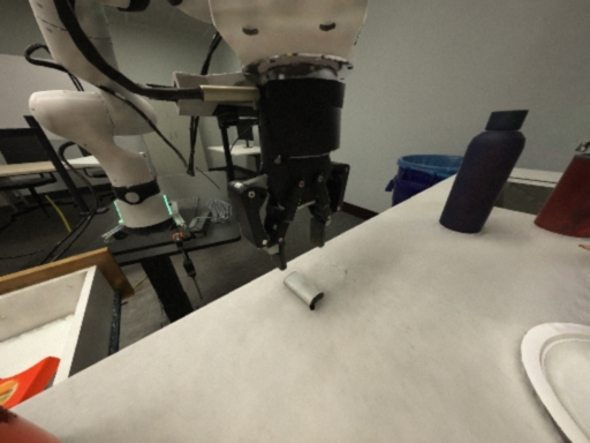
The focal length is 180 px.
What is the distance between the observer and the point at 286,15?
71 mm

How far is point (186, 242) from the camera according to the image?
60.9 centimetres

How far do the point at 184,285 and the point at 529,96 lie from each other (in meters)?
2.623

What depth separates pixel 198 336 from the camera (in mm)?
206

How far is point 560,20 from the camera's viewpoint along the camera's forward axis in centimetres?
97.2

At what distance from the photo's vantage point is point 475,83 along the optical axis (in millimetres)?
1268

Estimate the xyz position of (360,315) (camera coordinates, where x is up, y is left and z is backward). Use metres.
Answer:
(-0.115, -0.080, -0.224)

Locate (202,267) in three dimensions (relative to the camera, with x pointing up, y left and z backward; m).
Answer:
(-0.398, 0.812, -1.603)

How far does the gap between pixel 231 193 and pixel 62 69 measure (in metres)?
0.620

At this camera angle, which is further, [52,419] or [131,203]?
[131,203]

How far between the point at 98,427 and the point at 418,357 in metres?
0.283

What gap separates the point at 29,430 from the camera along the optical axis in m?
0.112

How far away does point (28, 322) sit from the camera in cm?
37.8

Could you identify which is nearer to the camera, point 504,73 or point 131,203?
point 131,203

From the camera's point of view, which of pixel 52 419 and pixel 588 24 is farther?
pixel 588 24

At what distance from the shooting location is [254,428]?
142 mm

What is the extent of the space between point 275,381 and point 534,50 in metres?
2.009
